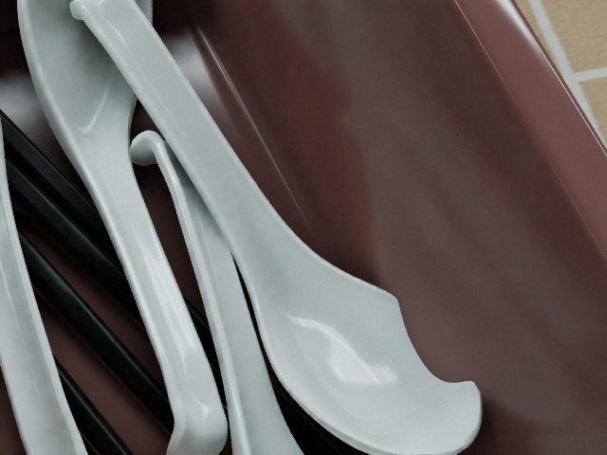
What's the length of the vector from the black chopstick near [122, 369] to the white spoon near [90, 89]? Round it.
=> Around 8 cm
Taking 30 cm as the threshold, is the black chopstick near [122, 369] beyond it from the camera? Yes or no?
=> Yes
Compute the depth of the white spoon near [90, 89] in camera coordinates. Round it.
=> Around 51 cm
